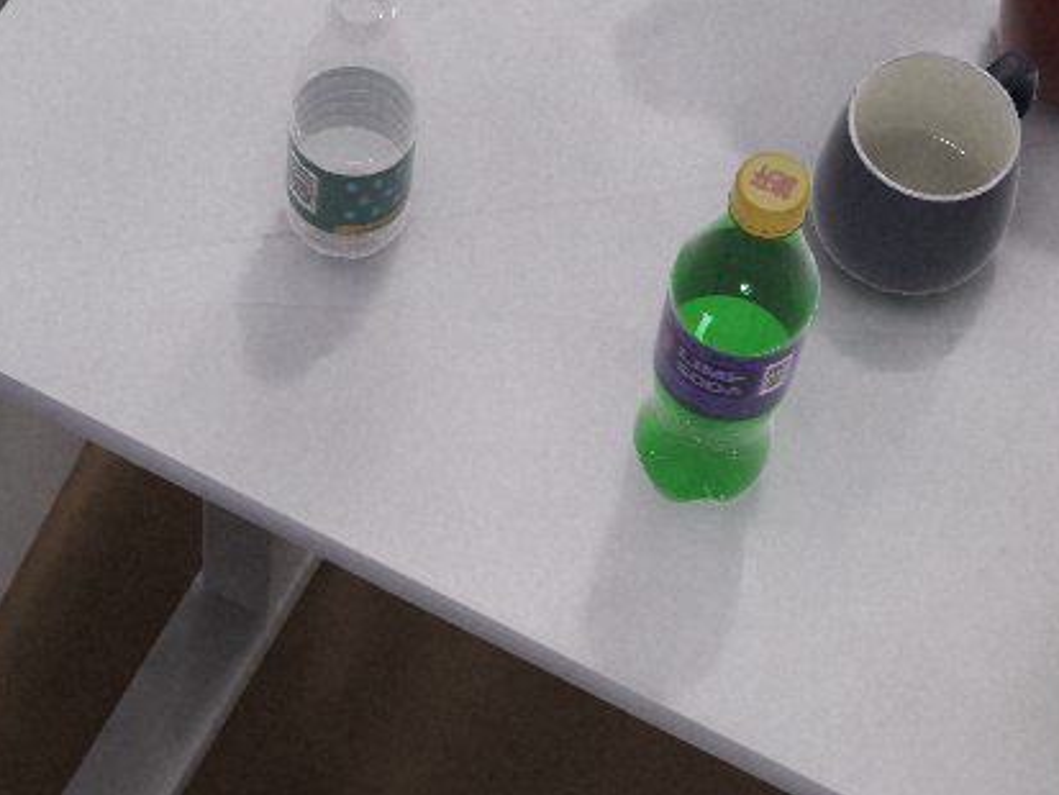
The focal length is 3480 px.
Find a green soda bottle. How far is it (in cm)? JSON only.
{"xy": [729, 324], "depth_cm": 141.3}
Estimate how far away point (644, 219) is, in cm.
163.9
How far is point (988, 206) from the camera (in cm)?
156.1
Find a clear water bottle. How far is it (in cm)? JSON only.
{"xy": [344, 214], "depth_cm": 158.1}
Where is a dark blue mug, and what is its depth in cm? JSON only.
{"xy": [914, 206], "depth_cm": 155.2}
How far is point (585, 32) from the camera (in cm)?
168.9
